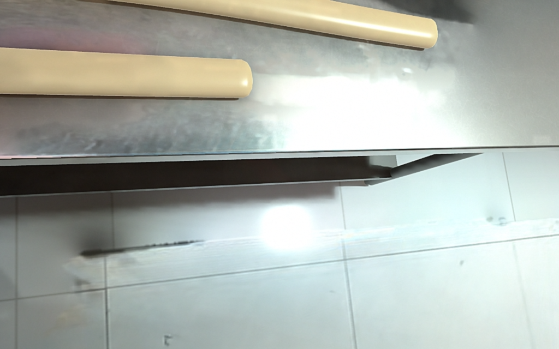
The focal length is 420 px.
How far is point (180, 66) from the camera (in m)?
0.568
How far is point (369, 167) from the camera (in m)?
1.386
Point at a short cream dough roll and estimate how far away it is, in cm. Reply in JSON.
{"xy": [74, 74], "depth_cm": 52.1}
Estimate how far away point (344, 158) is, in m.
1.361
